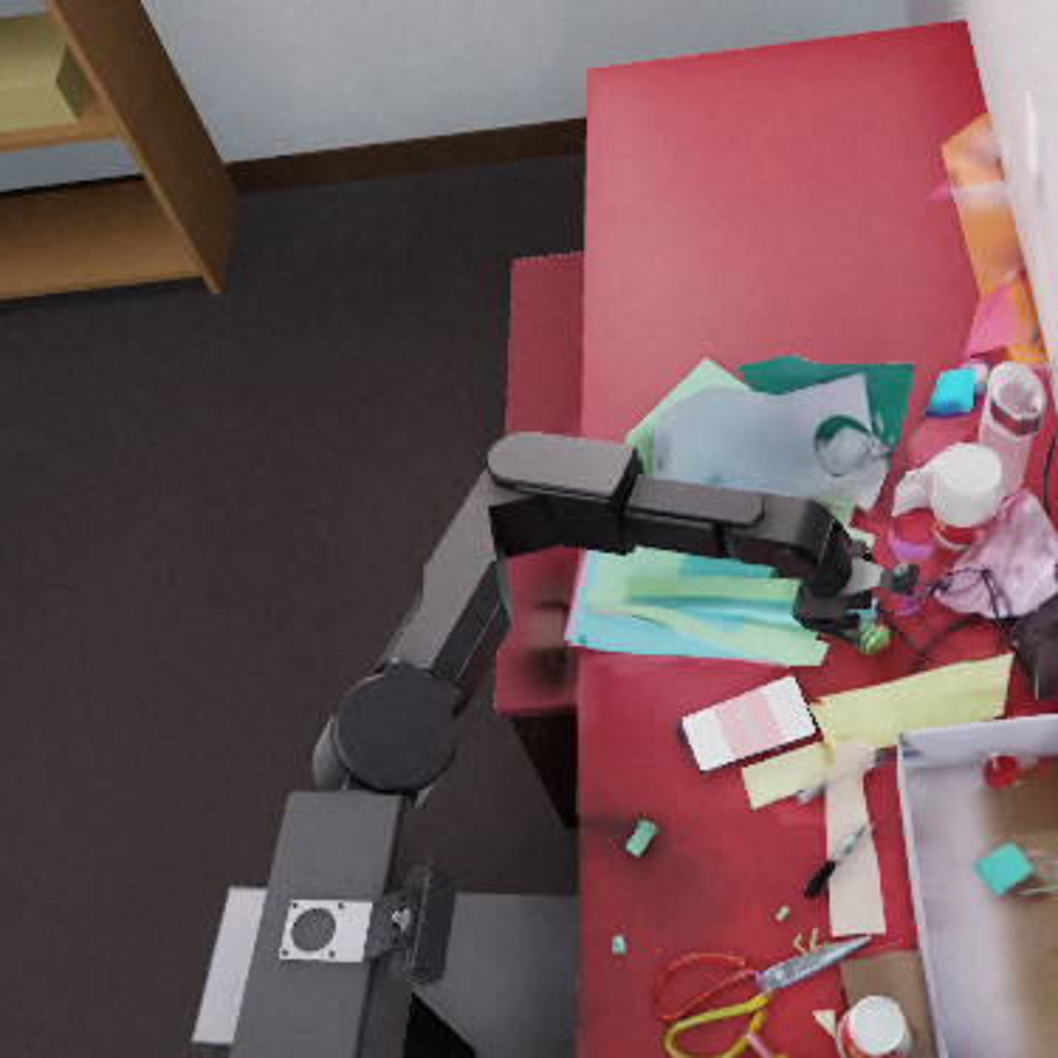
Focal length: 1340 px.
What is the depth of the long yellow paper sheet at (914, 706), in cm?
148.0
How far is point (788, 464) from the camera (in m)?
1.679
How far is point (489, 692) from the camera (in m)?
2.471
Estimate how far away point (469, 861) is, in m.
2.305
